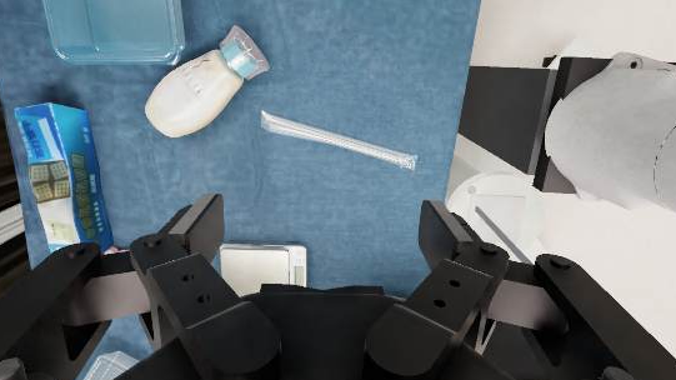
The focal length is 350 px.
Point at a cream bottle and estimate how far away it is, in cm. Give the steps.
Position in the image: (200, 103)
Opposite edges: (157, 129), (224, 62)
Size in pixels = √((224 − 157)² + (129 − 62)²) = 95 px
Actual size ≈ 11.5 cm
Depth = focal length × actual size / size in pixels = 350 × 11.5 / 95 = 42.4 cm
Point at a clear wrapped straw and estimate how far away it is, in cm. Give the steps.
Position in the image: (283, 123)
Opposite edges: (261, 119), (416, 164)
Size in pixels = √((416 − 261)² + (164 − 119)²) = 161 px
Actual size ≈ 21.0 cm
Depth = focal length × actual size / size in pixels = 350 × 21.0 / 161 = 45.7 cm
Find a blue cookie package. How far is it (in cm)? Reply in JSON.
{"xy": [63, 173], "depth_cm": 43.6}
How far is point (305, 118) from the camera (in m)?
0.456
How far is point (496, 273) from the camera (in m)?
0.095
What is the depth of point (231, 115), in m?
0.456
